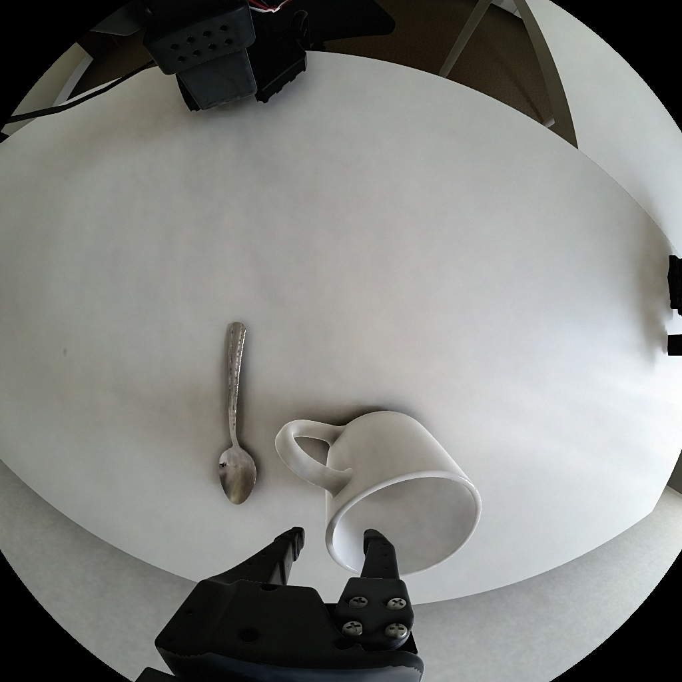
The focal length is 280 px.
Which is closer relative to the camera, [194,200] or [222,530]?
[194,200]

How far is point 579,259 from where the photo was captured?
0.624 ft

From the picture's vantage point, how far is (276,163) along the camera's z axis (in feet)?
0.56

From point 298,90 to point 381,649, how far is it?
308 mm

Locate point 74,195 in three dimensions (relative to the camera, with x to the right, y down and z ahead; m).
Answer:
(-0.270, -0.147, 0.156)

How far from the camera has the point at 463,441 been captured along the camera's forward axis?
0.674 ft

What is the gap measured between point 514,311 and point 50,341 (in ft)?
1.47

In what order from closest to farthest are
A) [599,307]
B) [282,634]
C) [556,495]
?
[282,634] < [599,307] < [556,495]

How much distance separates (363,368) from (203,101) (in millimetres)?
212

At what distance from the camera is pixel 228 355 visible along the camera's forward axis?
18.6cm

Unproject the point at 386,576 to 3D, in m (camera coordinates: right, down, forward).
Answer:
(0.017, 0.086, 0.073)

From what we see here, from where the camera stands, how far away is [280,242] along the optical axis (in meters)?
0.18

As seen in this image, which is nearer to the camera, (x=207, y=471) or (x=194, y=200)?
(x=194, y=200)

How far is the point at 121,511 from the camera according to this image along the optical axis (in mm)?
202

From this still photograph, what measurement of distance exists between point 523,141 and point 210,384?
0.35 m

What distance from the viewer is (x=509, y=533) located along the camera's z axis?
230 millimetres

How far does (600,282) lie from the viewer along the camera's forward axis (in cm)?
19.5
